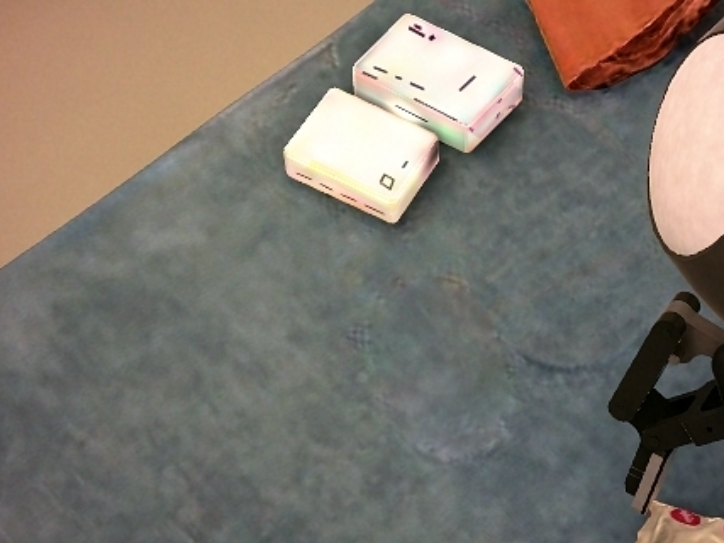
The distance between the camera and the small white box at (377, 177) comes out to 91.2 cm.
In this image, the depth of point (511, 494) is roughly 83.7 cm.
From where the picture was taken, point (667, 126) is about 49.0 cm away.
